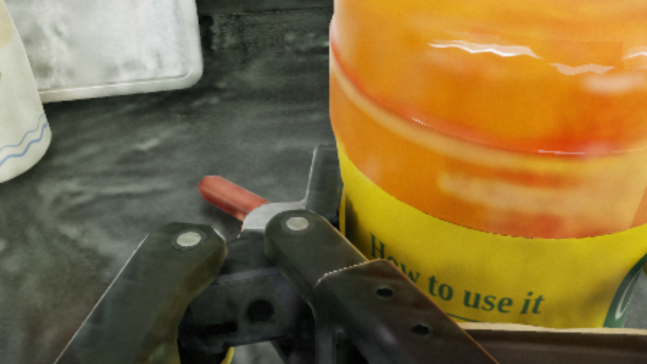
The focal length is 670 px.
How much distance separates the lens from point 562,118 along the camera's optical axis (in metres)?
0.09

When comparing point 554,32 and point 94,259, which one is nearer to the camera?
point 554,32

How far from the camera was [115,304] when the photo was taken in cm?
9.9

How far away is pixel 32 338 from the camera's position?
12.06 inches

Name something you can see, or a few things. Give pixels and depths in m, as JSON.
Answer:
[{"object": "red marker", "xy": [242, 199], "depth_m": 0.350}]

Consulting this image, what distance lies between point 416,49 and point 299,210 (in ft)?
0.13

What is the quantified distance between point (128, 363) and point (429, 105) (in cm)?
5.6

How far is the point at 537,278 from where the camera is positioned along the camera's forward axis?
117 millimetres

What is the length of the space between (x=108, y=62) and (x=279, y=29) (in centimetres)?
13.8

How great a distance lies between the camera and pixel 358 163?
0.398 feet

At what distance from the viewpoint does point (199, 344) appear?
120mm

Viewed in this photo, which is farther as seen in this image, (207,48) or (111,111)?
(207,48)

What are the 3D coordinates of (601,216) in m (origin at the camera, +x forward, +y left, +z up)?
(0.106, -0.044, -0.005)

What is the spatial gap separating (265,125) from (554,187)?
331 mm

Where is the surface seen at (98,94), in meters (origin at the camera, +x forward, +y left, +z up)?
(0.431, 0.142, 0.055)

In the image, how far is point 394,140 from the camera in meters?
0.11

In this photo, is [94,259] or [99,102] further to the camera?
[99,102]

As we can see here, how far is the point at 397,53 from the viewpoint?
0.332 ft
